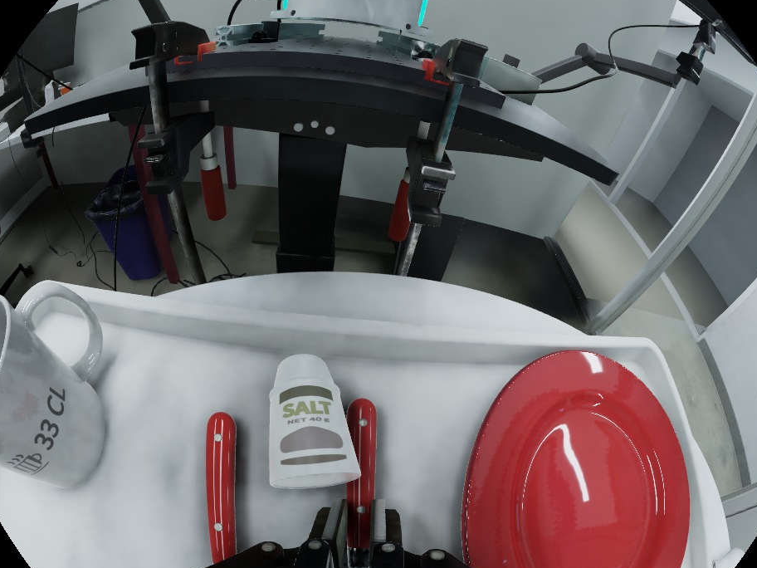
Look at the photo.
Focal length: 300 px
[INFO] depth to the red plate at <550, 482>: 0.164 m.
[INFO] the red plate at <550, 482> left-right relation to gripper: Right.
